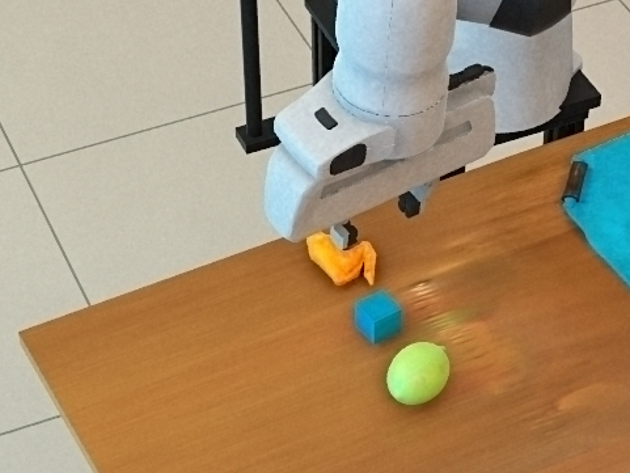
The Euclidean distance from the blue block near (x=383, y=320) to the green lime near (x=430, y=360) measures 0.08 meters.
The orange chicken wing near (x=339, y=260) is at a depth of 1.82 meters.
Taking depth into account, the orange chicken wing near (x=339, y=260) and the spot at pixel (x=452, y=360) are 0.14 meters apart.
From the lens, the green lime near (x=430, y=360) is about 1.69 meters away.
